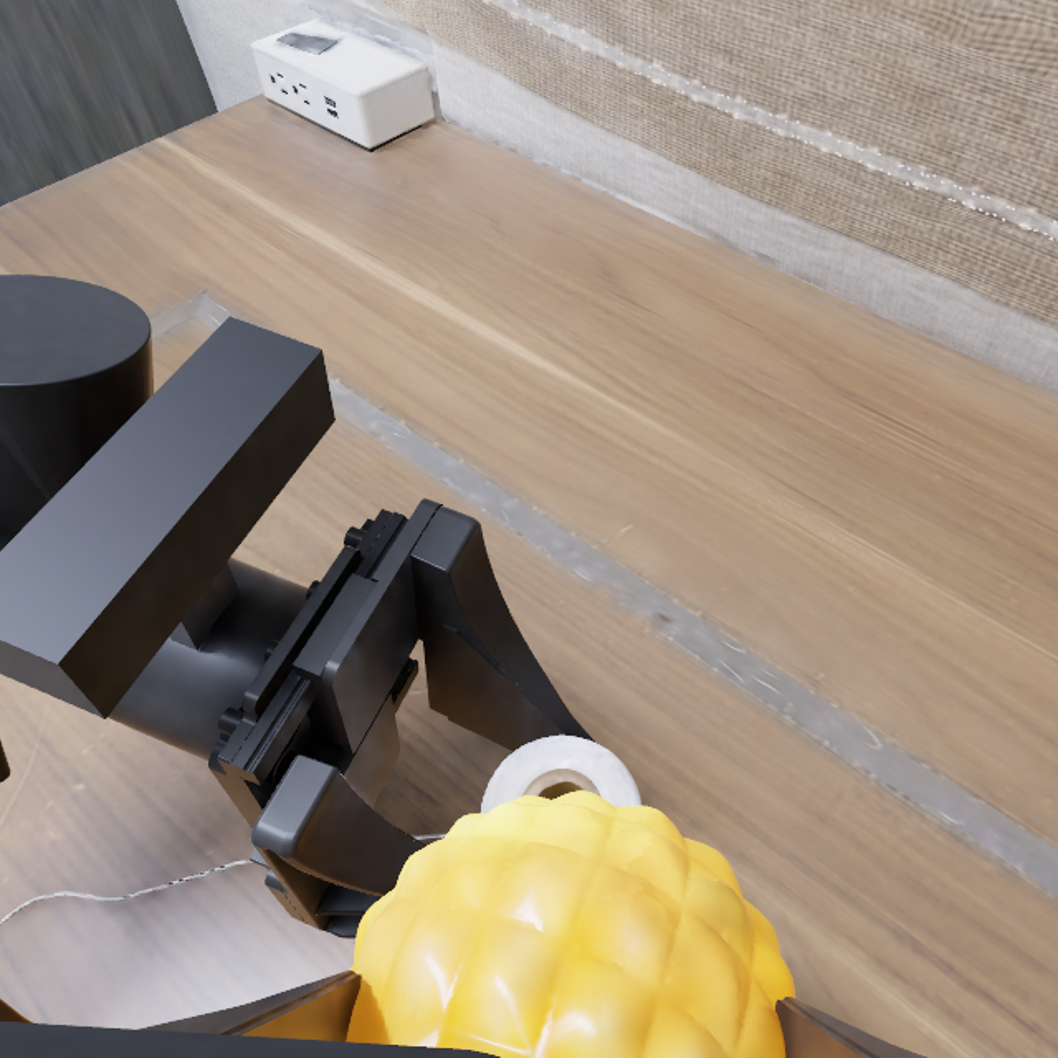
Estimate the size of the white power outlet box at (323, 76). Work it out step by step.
Physical size ~ 15.7 cm
Opposite edges: (249, 46), (428, 120)
Apparent size = sqrt((428 - 249)**2 + (120 - 46)**2) = 194 px
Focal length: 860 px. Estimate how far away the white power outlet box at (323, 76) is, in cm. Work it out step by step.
Distance from the camera = focal length * physical size / apparent size = 860 * 15.7 / 194 = 69.6 cm
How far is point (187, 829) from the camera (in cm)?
35.2
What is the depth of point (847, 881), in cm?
33.6
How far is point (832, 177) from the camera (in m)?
0.512
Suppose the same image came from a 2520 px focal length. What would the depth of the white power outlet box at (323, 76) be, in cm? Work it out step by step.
Distance from the camera = focal length * physical size / apparent size = 2520 * 15.7 / 194 = 203.9 cm
